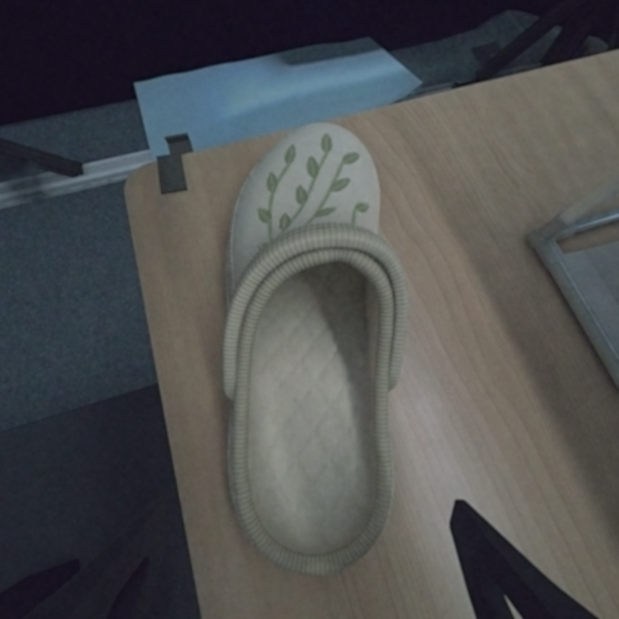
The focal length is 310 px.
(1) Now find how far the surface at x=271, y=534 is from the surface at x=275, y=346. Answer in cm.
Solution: 9.5 centimeters.
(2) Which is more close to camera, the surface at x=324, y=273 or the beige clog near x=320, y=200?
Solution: The beige clog near x=320, y=200.
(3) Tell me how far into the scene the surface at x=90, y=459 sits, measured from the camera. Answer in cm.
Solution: 53.1 centimeters.
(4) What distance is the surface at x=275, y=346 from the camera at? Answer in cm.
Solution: 19.0 centimeters.
